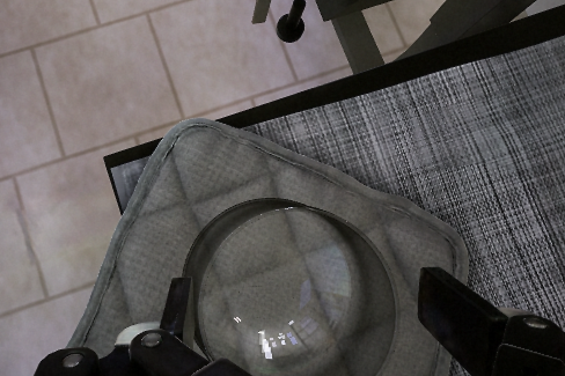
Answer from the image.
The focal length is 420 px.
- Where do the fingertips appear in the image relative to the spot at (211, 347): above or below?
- Above.
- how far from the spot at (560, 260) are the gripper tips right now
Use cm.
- 20.9 centimeters.
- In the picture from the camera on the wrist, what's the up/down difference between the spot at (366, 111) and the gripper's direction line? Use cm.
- 6.1 centimeters up.
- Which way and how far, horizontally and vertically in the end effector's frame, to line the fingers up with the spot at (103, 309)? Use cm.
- 9.7 centimeters left, 5.0 centimeters down.
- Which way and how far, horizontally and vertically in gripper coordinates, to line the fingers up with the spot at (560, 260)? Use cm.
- 18.7 centimeters right, 3.1 centimeters down.
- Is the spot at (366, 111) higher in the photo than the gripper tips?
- Yes.
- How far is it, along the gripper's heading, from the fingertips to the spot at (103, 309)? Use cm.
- 7.1 centimeters.
